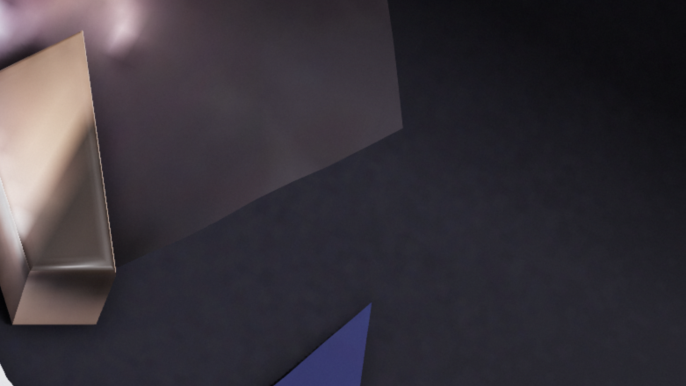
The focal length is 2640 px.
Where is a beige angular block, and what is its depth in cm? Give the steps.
Location: (15, 146)
Edge pixels: (16, 62), (52, 324)
Size in pixels = sqrt((52 - 16)**2 + (324 - 62)**2) = 264 px
True size ~ 4.6 cm
Distance from the camera = focal length * true size / size in pixels = 2640 * 4.6 / 264 = 46.0 cm
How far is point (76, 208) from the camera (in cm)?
43.7
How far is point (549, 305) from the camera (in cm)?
47.7
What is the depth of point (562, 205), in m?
0.49
